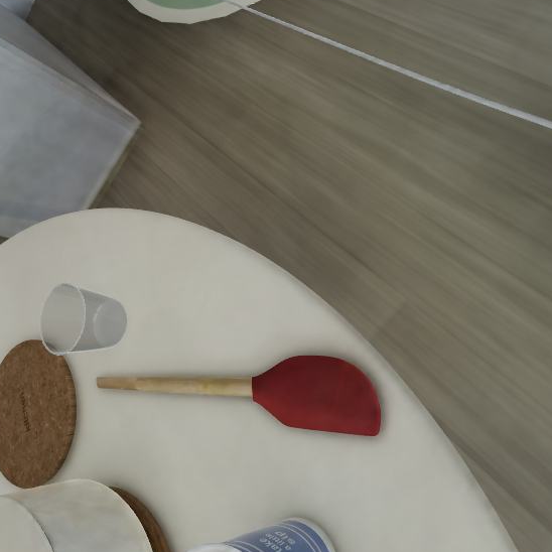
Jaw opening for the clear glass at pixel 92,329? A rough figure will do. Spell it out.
nine centimetres
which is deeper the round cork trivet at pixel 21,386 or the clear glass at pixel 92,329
the round cork trivet
